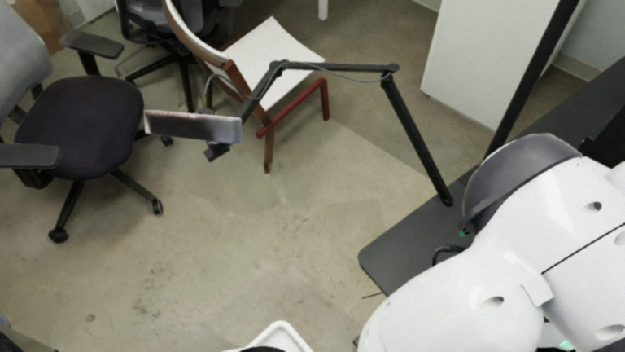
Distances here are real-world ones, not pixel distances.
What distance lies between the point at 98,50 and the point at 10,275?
1.007m

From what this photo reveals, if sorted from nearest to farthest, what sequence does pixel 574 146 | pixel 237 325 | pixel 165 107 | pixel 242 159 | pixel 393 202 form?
pixel 574 146 < pixel 237 325 < pixel 393 202 < pixel 242 159 < pixel 165 107

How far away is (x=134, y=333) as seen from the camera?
1.794m

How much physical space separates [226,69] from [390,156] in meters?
1.016

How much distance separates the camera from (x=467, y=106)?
7.543 ft

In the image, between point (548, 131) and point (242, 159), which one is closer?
point (548, 131)

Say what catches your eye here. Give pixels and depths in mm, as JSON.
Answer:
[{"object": "desk chair", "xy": [70, 140], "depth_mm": 1831}]

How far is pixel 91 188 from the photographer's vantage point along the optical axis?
85.40 inches

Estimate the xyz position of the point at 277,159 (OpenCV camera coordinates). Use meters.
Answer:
(-0.172, -0.081, 2.252)

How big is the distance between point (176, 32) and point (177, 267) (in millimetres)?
947

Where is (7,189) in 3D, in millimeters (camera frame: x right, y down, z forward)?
(-1430, 63, 2172)

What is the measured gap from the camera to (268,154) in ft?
6.866

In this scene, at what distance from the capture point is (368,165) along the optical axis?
2225mm

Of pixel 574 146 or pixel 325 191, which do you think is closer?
pixel 574 146

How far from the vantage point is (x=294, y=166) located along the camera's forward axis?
2.227 meters

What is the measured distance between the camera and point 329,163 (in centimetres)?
223.5

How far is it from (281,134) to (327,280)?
0.800 metres

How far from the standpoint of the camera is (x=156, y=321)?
1.819 m
